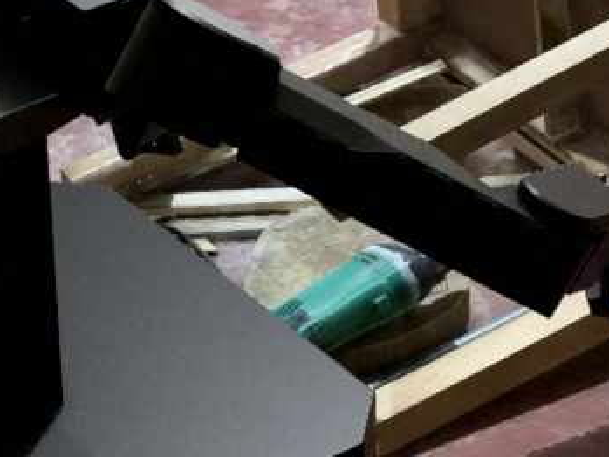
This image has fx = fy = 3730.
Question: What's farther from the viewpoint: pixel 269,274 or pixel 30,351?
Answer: pixel 269,274

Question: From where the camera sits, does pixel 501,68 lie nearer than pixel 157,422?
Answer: no

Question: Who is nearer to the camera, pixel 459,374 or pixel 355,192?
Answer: pixel 355,192

